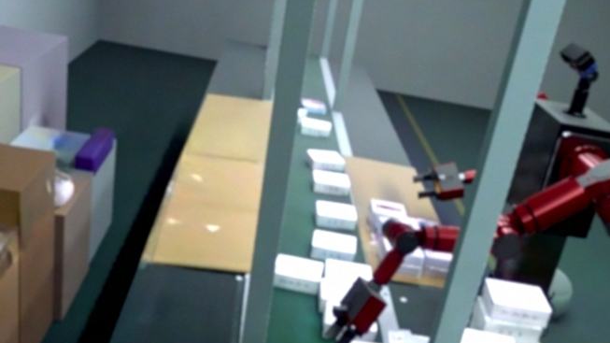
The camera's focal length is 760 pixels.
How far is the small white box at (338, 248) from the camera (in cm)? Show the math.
Actual size ≈ 13.0 cm
Edge pixels: (312, 244), (354, 251)
Size in pixels = √((354 − 312)² + (251 − 244)²) = 43 px
Depth = focal length × actual size ÷ size in pixels = 760 × 13.0 ÷ 43 = 229.8 cm
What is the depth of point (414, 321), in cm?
210.2
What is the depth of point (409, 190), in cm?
310.8
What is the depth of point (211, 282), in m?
2.072
